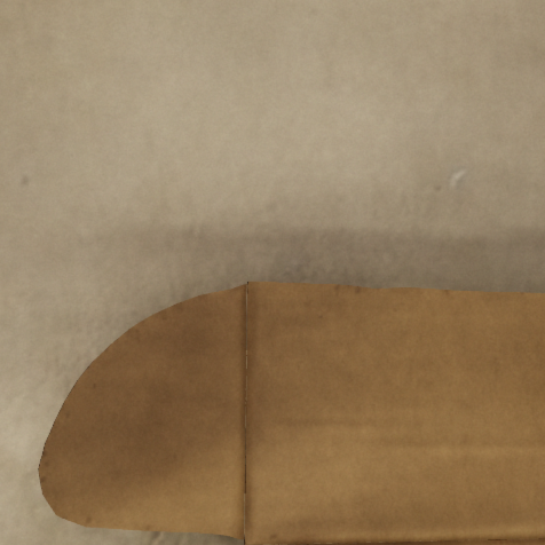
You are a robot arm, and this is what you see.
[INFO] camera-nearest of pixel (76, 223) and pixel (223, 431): Pixel (223, 431).
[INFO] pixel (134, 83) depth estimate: 20.2 cm.
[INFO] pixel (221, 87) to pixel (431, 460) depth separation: 5.3 cm.
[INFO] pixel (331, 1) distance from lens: 21.8 cm.
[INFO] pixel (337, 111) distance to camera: 21.3 cm.
